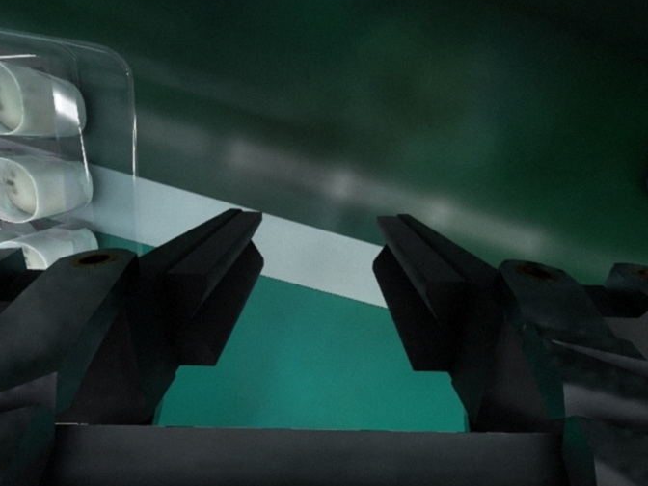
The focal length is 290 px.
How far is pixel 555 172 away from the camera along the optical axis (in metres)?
0.17

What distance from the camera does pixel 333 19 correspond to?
14.3cm

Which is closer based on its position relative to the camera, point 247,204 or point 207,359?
point 207,359

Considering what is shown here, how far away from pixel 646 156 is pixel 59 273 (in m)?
0.26

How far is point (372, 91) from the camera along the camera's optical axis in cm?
15.4

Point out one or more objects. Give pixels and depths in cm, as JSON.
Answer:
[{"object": "white casing", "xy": [13, 112], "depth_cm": 13.0}]

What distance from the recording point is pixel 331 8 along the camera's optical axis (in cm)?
14.2

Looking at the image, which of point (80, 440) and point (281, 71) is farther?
point (281, 71)

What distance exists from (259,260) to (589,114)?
196 mm

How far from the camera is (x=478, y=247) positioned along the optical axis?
0.18 m

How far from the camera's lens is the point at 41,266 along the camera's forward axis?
0.16 metres

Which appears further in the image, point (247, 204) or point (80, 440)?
point (247, 204)

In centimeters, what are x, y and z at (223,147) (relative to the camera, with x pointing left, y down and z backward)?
(5.8, -5.6, -16.3)

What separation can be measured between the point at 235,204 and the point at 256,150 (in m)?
0.04

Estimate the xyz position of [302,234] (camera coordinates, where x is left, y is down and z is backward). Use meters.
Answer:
(0.014, -0.005, -0.181)

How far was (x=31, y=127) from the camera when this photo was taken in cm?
12.6

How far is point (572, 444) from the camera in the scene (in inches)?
0.84

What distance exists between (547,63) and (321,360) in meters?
0.23
